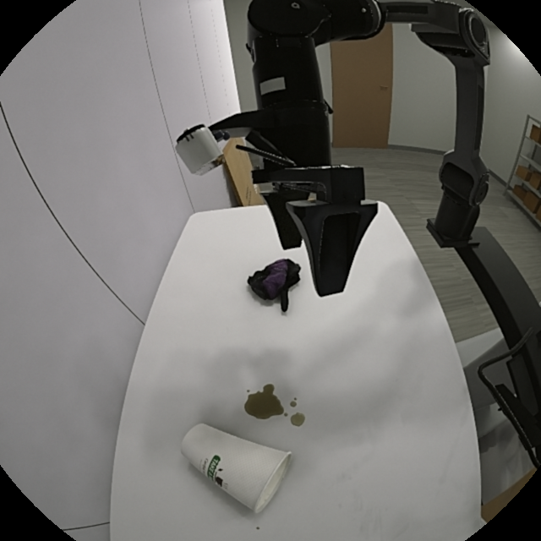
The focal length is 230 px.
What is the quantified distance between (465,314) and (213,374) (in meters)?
1.48

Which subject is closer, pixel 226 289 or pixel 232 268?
pixel 226 289

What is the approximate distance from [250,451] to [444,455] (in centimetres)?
27.6

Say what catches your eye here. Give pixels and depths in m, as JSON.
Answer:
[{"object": "white paper cup", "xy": [259, 465], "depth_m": 0.174}]

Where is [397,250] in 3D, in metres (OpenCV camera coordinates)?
(0.281, -0.044, 0.452)

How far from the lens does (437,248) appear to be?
4.669ft

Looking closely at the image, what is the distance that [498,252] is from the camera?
37.2 centimetres

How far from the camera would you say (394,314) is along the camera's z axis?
35.3 cm

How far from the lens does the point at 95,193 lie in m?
0.27

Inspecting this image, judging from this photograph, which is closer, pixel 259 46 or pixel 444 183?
pixel 259 46

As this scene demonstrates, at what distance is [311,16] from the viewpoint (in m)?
0.10

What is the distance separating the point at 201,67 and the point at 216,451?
1.11 meters

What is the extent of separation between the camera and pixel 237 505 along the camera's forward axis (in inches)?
7.20

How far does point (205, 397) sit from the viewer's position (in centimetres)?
29.6

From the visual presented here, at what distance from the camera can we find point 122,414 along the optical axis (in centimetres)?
27.2

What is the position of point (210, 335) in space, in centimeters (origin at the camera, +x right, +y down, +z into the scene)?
(-10.1, 10.9, 36.8)

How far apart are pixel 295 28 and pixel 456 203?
1.323ft

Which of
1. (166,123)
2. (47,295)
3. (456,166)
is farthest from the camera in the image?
(166,123)
